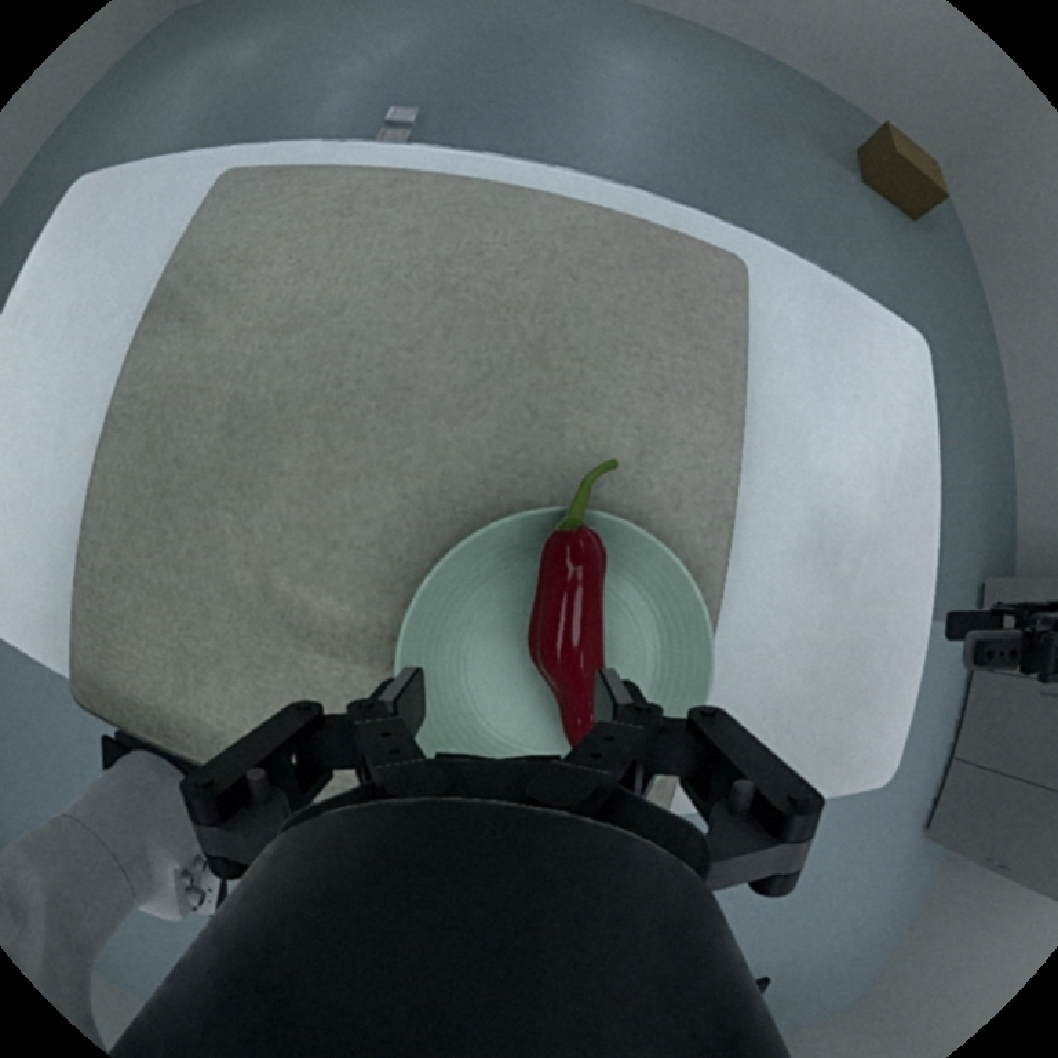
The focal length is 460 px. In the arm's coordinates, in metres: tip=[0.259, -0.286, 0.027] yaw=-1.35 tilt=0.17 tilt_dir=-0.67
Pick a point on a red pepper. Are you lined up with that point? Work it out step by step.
Red pepper: pixel (569, 548)
Going straight down, the gripper lands at: (492, 643)
Offset right in the image ≈ 0.038 m
Offset up in the image ≈ 0.058 m
Image right, in the arm's axes = (cos(yaw), sin(yaw)) = (cos(-1.35), sin(-1.35)) = (0.219, -0.976)
Image up, in the arm's axes = (-sin(yaw), cos(yaw)) = (0.976, 0.219)
Move = offset right * image right + offset up * image up = 0.038 * (0.219, -0.976) + 0.058 * (0.976, 0.219) = (0.065, -0.024) m
Target = tip + move = (0.259, -0.286) + (0.065, -0.024) = (0.324, -0.310) m
Distance to move = sqrt(0.065^2 + (-0.024)^2) = 0.069 m
Lined up (within 0.02 m)? 0.069 >= 0.02, so no
